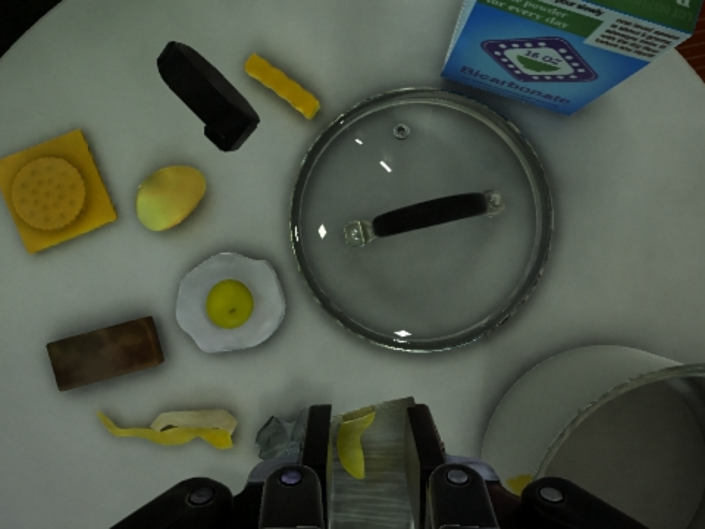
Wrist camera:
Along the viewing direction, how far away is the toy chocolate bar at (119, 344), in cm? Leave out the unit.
31.9
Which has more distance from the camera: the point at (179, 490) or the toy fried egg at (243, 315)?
toy fried egg at (243, 315)
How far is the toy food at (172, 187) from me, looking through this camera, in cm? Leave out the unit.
31.8
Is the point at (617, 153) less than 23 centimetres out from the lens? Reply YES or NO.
NO
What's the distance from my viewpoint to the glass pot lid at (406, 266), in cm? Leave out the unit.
30.3
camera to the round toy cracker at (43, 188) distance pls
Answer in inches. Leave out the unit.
12.6
